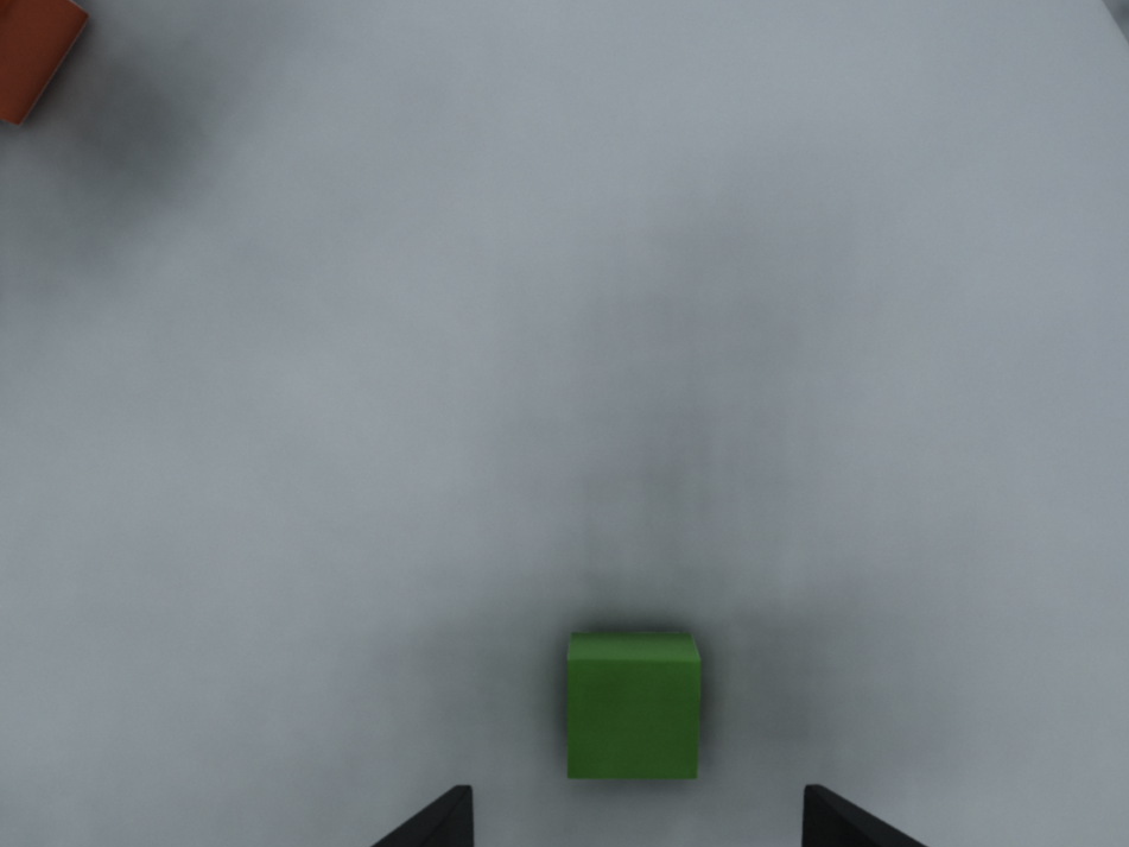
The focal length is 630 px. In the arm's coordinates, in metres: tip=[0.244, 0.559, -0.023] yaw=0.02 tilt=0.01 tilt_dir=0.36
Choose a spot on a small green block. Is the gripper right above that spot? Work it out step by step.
Small green block: at (641, 691)
Spot straight below the gripper: (630, 726)
Offset right in the image ≈ 0.003 m
Offset up in the image ≈ 0.008 m
Image right, in the arm's axes = (cos(yaw), sin(yaw)) = (cos(0.02), sin(0.02)) = (1.000, 0.020)
Image up, in the arm's axes = (-sin(yaw), cos(yaw)) = (-0.020, 1.000)
Move = offset right * image right + offset up * image up = 0.003 * (1.000, 0.020) + 0.008 * (-0.020, 1.000) = (0.003, 0.008) m
Target = tip + move = (0.244, 0.559) + (0.003, 0.008) = (0.247, 0.567) m
Length of the move = sqrt(0.003^2 + 0.008^2) = 0.009 m
Lined up (within 0.02 m)? 0.009 < 0.02, so yes
